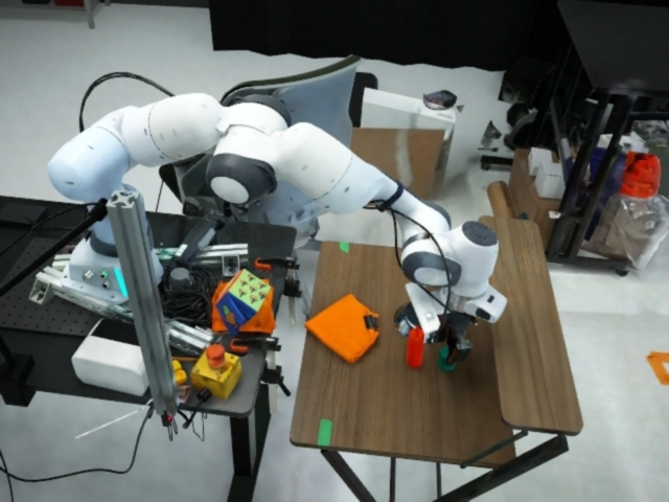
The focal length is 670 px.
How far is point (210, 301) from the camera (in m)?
1.495
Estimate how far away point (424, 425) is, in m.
1.371
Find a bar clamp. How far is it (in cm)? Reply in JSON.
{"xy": [272, 342], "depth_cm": 141.8}
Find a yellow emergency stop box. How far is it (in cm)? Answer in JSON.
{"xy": [225, 375], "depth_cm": 133.4}
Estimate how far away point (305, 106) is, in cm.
185.0
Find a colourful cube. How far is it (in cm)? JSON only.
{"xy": [239, 295], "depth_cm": 142.7}
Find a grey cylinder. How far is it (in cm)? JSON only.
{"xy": [182, 279], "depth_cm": 148.7}
